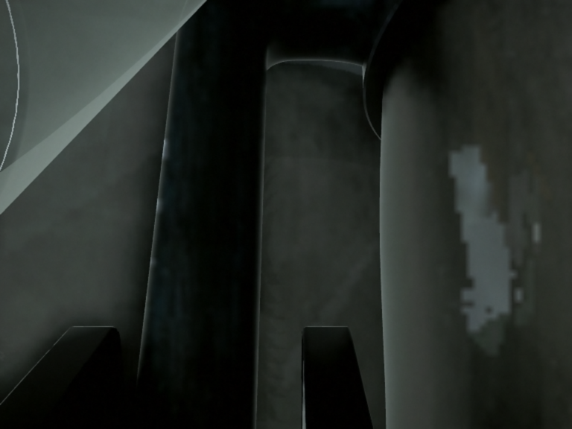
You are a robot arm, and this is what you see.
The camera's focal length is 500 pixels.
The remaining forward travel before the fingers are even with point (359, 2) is four centimetres.
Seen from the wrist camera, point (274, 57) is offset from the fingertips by one centimetre to the right.
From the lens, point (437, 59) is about nine centimetres away.
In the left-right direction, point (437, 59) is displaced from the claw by four centimetres to the right.
